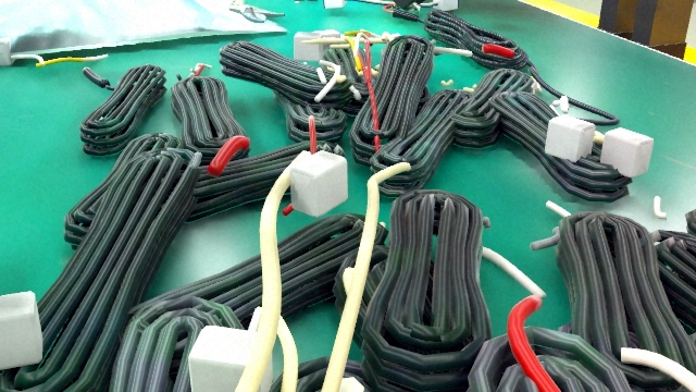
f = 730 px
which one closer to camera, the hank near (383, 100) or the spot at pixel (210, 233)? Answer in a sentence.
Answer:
Of the hank near (383, 100) and the spot at pixel (210, 233), the shallower in depth is the spot at pixel (210, 233).
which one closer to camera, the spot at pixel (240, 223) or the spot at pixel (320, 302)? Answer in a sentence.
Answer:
Of the spot at pixel (240, 223) and the spot at pixel (320, 302), the shallower in depth is the spot at pixel (320, 302).
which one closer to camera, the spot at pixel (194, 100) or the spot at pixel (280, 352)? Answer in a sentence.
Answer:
Of the spot at pixel (194, 100) and the spot at pixel (280, 352), the shallower in depth is the spot at pixel (280, 352).
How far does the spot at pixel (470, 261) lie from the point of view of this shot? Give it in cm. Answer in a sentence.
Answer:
The distance between the lens and the spot at pixel (470, 261) is 25.1cm.
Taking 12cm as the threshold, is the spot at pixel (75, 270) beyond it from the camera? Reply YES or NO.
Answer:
YES
